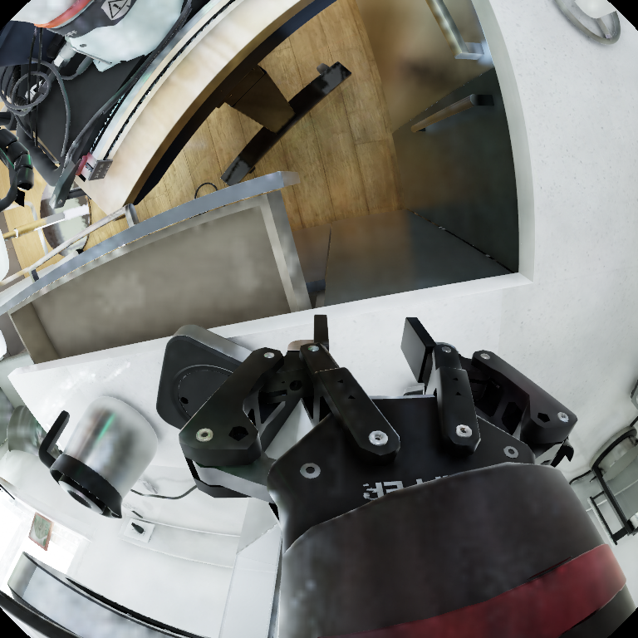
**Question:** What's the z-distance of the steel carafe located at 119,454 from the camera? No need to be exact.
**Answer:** ~35cm

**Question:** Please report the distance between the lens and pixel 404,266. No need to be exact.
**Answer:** ~47cm

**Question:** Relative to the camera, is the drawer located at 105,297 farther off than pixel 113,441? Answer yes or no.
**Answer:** yes

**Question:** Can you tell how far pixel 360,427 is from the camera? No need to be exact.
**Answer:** ~8cm

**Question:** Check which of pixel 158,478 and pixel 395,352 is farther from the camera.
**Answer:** pixel 158,478

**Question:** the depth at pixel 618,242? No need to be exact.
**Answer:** ~25cm

